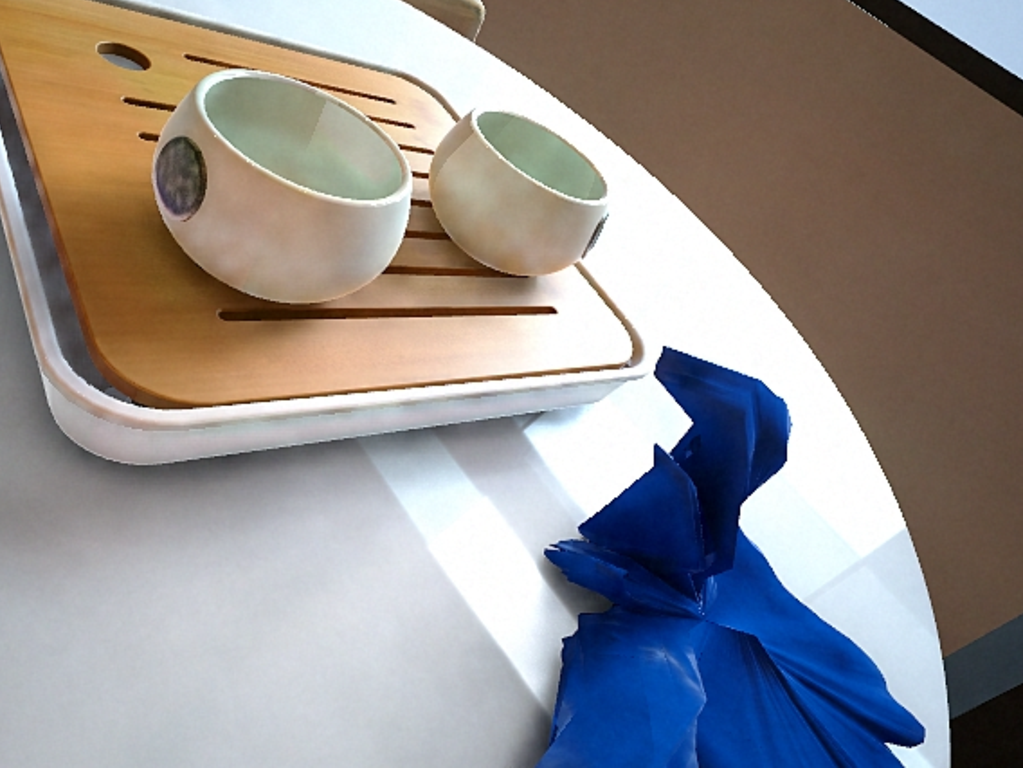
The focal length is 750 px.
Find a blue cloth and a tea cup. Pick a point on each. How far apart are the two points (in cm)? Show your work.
Blue cloth: at (679, 662), depth: about 17.8 cm
Tea cup: at (258, 224), depth: about 16.8 cm
Gap in the image plane: about 14.2 cm
Depth gap = 17.8 - 16.8 = 1.0 cm
Straight-line distance = sqrt(gap in the image plane^2 + depth gap^2) = sqrt(14.2^2 + 1.0^2) = 14.2 cm
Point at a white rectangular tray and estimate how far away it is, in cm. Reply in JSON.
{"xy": [244, 431], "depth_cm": 17.5}
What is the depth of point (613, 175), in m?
0.486
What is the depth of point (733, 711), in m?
0.184
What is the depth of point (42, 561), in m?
0.147
